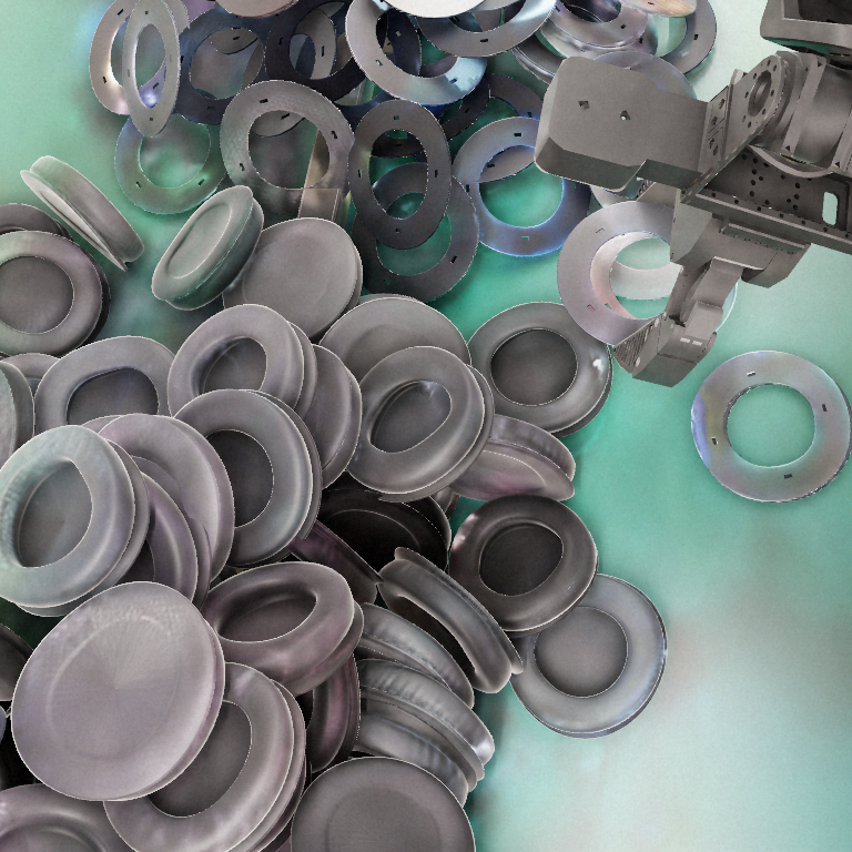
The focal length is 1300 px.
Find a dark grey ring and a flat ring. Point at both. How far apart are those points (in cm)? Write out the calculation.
Dark grey ring: pixel (424, 407), depth ≈ 76.6 cm
Flat ring: pixel (636, 214), depth ≈ 80.6 cm
Offset across the image ≈ 17.6 cm
Depth offset = 80.6 - 76.6 = 4.0 cm
Straight-line distance = √(offset across the image² + depth offset²) = √(17.6² + 4.0²) = 18.0 cm
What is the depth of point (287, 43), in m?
0.895
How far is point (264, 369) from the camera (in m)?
0.758
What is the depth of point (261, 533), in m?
0.696
